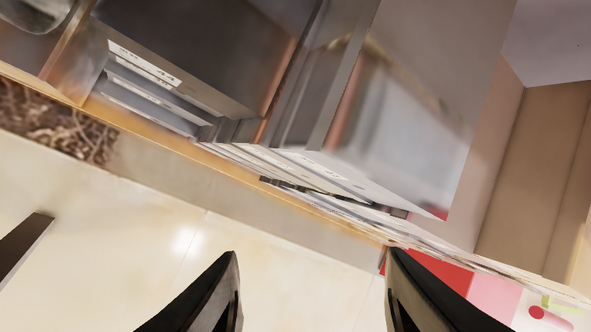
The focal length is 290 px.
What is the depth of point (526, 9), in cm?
73.6
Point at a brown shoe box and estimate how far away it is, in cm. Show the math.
Position in the image: (533, 165)
Endpoints: (522, 278), (540, 86)
Span in pixels = √((540 − 522)² + (278 − 86)²) = 193 px
Actual span ≈ 34.1 cm
Depth = focal length × actual span / span in pixels = 290 × 34.1 / 193 = 51.2 cm
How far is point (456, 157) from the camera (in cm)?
37.0
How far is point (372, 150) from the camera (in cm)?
29.6
